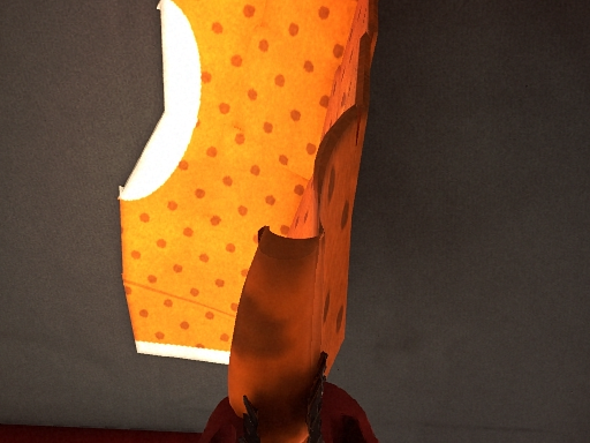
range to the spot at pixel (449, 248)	50.0 cm
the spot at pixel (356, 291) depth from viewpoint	52.5 cm
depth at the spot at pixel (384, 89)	44.9 cm
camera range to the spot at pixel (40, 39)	45.4 cm
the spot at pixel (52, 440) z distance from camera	60.5 cm
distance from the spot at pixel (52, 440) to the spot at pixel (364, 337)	31.6 cm
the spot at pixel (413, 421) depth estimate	58.2 cm
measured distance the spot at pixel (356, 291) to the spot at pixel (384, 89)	16.9 cm
